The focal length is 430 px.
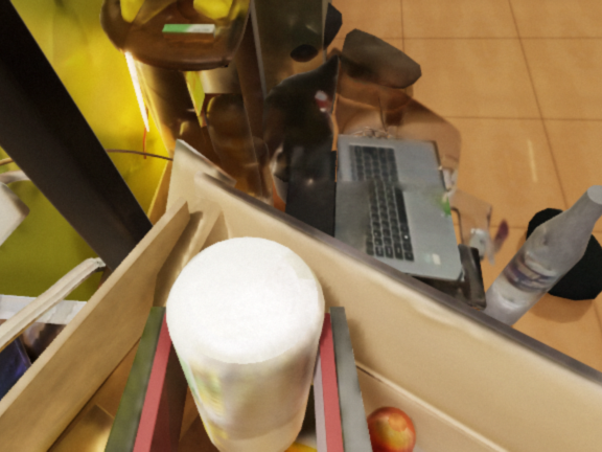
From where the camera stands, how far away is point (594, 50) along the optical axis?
149.0 cm

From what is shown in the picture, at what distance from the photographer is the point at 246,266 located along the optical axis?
0.308 ft

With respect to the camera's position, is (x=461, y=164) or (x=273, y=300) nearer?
(x=273, y=300)

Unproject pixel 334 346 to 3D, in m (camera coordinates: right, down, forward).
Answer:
(0.007, 0.026, 0.096)

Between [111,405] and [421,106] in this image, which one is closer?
[111,405]

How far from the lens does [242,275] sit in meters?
0.09

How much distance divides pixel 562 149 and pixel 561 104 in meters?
0.19

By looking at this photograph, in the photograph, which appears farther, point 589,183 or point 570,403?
point 589,183

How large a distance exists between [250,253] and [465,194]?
119.9 cm

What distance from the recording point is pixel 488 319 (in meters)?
0.09

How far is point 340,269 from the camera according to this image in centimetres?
10.8

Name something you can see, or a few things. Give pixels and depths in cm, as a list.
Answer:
- white bottle [273,319]: 8.6 cm

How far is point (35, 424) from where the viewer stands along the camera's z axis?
0.376 ft

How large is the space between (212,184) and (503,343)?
3.04 inches

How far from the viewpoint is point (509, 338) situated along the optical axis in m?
0.09

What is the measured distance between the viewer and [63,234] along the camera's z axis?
0.78 meters

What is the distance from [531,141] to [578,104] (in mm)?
229

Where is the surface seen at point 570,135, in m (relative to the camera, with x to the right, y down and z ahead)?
(0.777, -0.262, 1.295)
